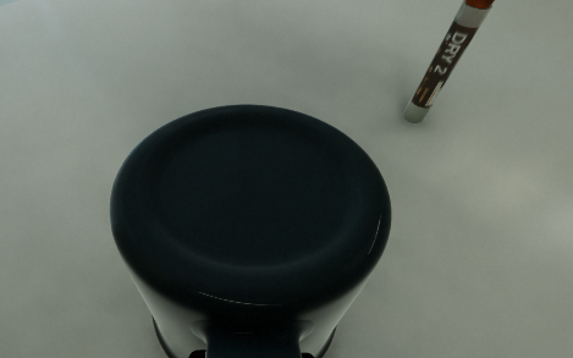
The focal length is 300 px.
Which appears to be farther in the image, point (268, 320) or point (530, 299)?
point (530, 299)

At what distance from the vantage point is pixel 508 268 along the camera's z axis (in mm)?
207

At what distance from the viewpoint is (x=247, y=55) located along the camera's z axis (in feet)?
1.08

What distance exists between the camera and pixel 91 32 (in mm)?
331

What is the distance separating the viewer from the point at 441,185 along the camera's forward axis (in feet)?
0.80

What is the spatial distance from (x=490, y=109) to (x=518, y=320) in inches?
7.66

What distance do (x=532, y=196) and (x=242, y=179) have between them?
24.2 centimetres

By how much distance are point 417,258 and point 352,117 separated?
5.29 inches

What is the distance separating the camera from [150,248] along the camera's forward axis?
0.245ft

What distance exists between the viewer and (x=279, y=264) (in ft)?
0.26

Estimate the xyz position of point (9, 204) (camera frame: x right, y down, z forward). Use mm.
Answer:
(-201, 18, 189)

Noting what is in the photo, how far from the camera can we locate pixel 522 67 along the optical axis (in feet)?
1.16

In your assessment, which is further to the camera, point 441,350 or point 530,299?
point 530,299

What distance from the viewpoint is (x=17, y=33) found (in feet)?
1.04

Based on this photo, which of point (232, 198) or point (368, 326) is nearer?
point (232, 198)

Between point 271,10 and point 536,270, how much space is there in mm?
372

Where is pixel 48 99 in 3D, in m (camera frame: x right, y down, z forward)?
(-0.225, -0.074, 0.258)

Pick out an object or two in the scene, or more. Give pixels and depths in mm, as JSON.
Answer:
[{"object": "dark blue mug", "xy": [259, 251], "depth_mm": 82}]
